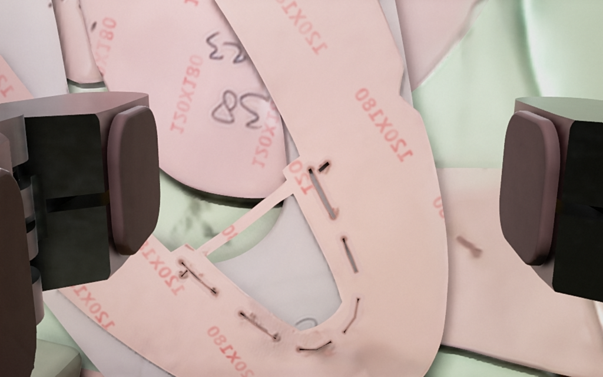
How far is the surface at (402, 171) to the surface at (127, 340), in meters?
0.140
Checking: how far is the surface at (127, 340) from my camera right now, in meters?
0.267
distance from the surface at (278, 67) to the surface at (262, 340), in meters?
0.115
